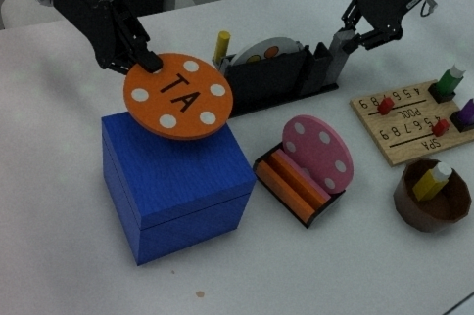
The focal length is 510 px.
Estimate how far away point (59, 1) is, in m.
0.525
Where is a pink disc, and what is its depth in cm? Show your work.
Pixel: (320, 158)
Endpoints: (288, 120), (350, 182)
Size in pixels = sqrt((350 - 288)^2 + (182 - 120)^2) = 88 px
Physical size: about 10.2 cm
Depth = focal length * physical size / size in pixels = 510 * 10.2 / 88 = 59.1 cm
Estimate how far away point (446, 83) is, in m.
0.773
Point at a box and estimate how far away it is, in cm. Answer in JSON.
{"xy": [188, 192], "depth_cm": 47.4}
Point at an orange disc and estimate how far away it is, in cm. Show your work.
Pixel: (192, 103)
Endpoints: (123, 96), (232, 96)
Size in pixels = 232 - 123 = 109 px
Physical size: about 10.3 cm
Depth = focal length * physical size / size in pixels = 510 * 10.3 / 109 = 48.2 cm
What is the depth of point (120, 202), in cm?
52.3
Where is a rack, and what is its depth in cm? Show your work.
Pixel: (279, 180)
Endpoints: (267, 151), (327, 211)
Size in pixels = sqrt((327 - 267)^2 + (211 - 151)^2) = 85 px
Physical size: about 10.3 cm
Depth = focal length * physical size / size in pixels = 510 * 10.3 / 85 = 61.8 cm
